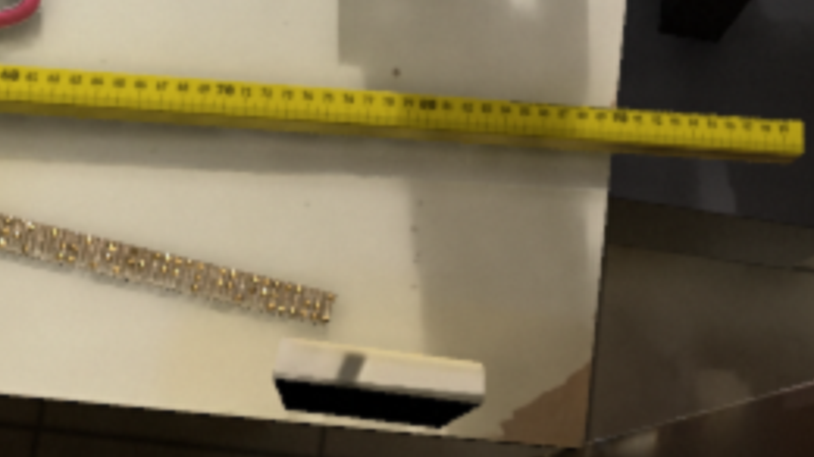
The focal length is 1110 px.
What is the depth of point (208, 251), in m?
0.550
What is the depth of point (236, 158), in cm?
56.0
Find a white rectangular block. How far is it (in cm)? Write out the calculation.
Location: (427, 383)
Opposite edges: (273, 371), (484, 399)
Size in the image = √((484 − 273)² + (399 − 371)²) = 213 px
Actual size ≈ 6.8 cm
Distance = focal length × actual size / size in the image = 1110 × 6.8 / 213 = 35.4 cm
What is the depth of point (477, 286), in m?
0.569
